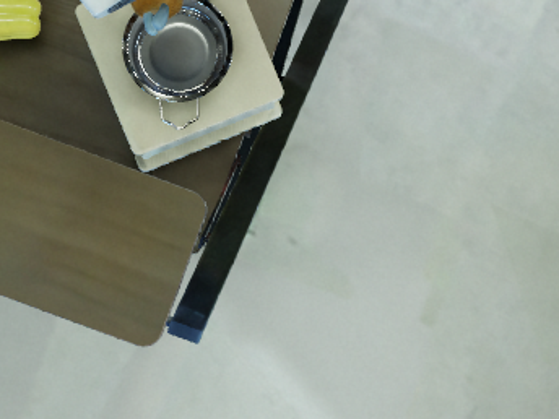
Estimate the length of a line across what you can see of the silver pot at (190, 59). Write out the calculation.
Actual size: about 9.8 cm
Edges: (139, 85), (227, 22)
Size in the image = sqrt((227 - 139)^2 + (85 - 22)^2) = 108 px
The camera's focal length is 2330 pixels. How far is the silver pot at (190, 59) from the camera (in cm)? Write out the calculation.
Depth = focal length * actual size / size in the image = 2330 * 9.8 / 108 = 211.4 cm
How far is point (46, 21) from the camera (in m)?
2.238
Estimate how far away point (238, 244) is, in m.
2.236
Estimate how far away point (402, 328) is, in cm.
293.2
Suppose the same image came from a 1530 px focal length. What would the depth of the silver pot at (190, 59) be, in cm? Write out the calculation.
Depth = focal length * actual size / size in the image = 1530 * 9.8 / 108 = 138.8 cm
